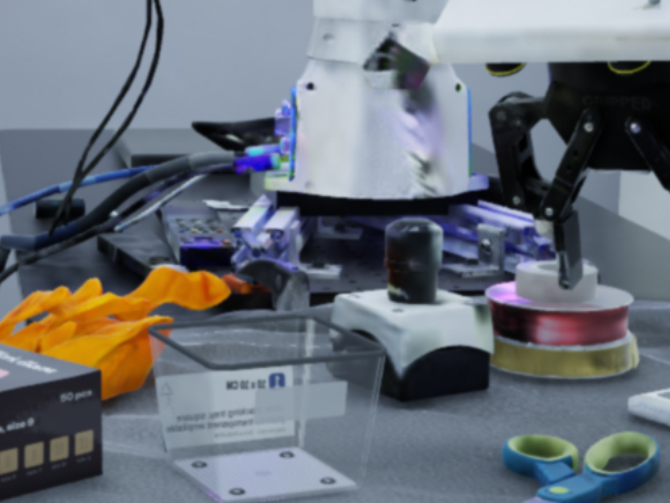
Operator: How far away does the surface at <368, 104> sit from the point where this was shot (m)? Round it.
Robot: In camera coordinates, the surface at <368, 104> has a depth of 1.5m.
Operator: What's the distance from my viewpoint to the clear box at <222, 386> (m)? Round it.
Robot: The camera is separated from the clear box at <222, 386> by 1.0m.
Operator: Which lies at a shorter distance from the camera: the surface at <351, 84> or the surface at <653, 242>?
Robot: Comparing the surface at <351, 84> with the surface at <653, 242>, the nearer to the camera is the surface at <351, 84>.
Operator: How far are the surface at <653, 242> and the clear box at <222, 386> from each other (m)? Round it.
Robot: The direct distance between the surface at <653, 242> and the clear box at <222, 386> works out to 0.9m.
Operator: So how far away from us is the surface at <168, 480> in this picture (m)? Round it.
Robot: The estimated depth of the surface at <168, 480> from the camera is 1.0m.
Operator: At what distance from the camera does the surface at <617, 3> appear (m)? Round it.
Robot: Looking through the camera, the surface at <617, 3> is about 0.9m away.
